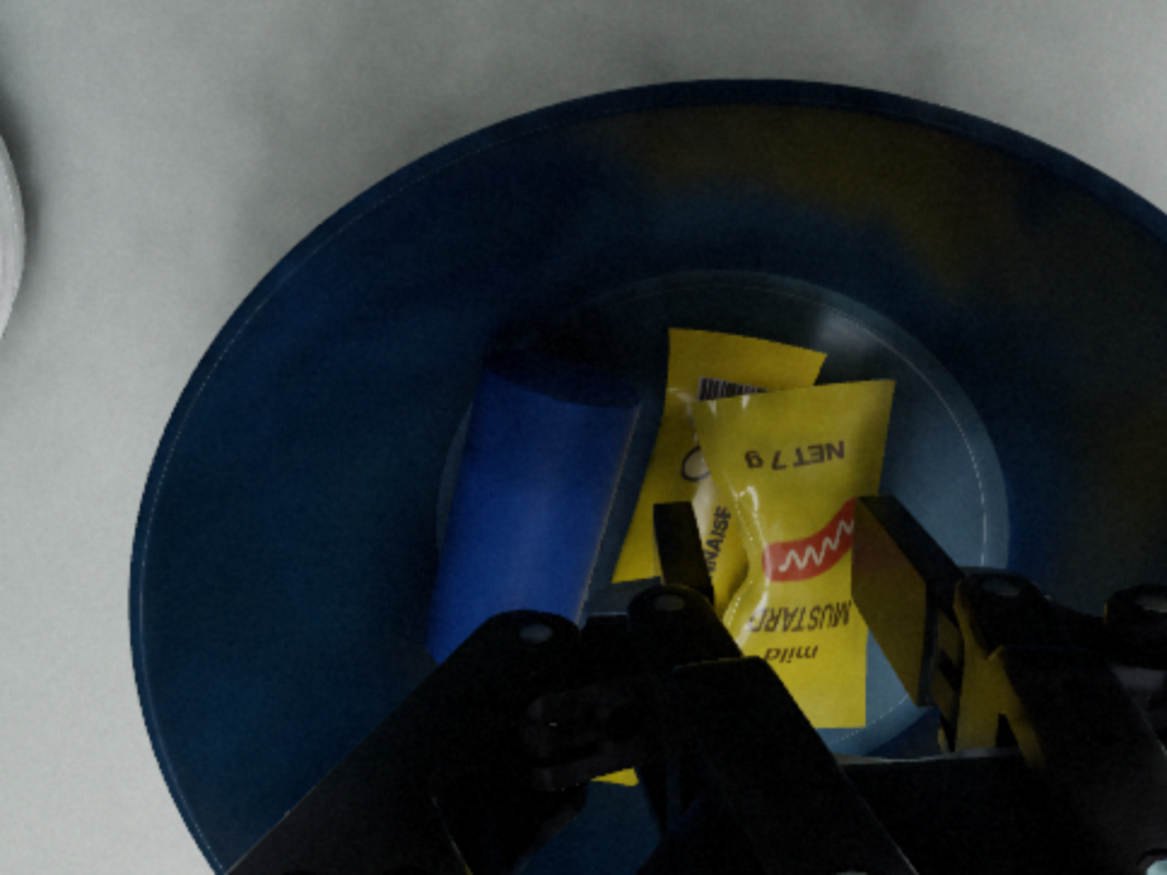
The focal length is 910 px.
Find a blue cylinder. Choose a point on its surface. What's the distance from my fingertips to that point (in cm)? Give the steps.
Where the fingertips would meet: pixel (770, 548), depth: about 17.2 cm
Blue cylinder: pixel (560, 444), depth: about 15.6 cm
Forward = object depth - fingertip depth = 15.6 - 17.2 = -1.6 cm
Right of the fingertips: about -3.9 cm
Down from the fingertips: about -1.9 cm
Straight-line distance = sqrt(forward^2 + right^2 + down^2) = sqrt((-1.6)^2 + (-3.9)^2 + (-1.9)^2) = 4.6 cm
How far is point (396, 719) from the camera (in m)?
0.10
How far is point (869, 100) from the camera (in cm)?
10.3
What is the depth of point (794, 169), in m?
0.12
